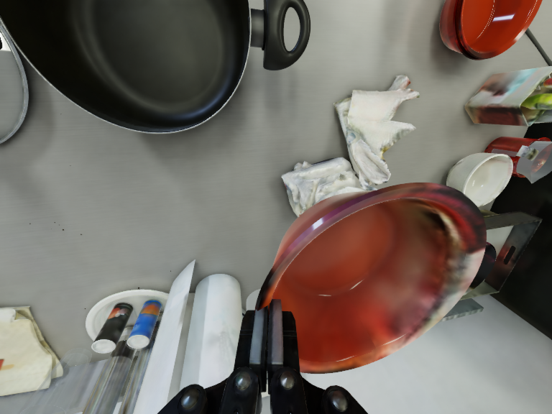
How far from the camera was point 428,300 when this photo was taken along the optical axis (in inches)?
6.54

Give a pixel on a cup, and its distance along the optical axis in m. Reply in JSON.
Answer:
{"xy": [535, 164], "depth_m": 0.486}

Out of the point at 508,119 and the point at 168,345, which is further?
the point at 508,119

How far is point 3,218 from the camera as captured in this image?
0.365 m

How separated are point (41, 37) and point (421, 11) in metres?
0.565

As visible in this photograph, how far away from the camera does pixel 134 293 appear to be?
46.4cm

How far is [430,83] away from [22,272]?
0.904m

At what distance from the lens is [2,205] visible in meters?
0.357

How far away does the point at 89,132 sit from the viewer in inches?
13.39

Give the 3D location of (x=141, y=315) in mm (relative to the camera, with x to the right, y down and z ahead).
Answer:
(-299, 241, 463)

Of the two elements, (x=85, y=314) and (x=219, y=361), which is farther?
(x=85, y=314)

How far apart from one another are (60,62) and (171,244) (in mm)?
330

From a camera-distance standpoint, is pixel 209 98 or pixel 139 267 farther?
pixel 139 267

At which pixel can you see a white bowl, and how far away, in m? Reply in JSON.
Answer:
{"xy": [480, 173], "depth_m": 0.524}

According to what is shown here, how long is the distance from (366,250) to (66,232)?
526 millimetres

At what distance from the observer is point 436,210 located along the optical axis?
0.429 feet

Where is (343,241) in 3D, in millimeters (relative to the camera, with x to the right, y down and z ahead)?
(56, 29, 174)

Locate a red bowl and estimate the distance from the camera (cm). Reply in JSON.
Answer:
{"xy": [371, 262], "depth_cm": 19.5}

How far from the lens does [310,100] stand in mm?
391

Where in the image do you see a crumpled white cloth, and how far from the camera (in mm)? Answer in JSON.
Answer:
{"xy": [357, 120], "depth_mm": 389}

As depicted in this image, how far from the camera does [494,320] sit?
0.640 m

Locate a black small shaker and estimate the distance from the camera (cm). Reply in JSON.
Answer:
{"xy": [117, 314], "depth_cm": 45.8}
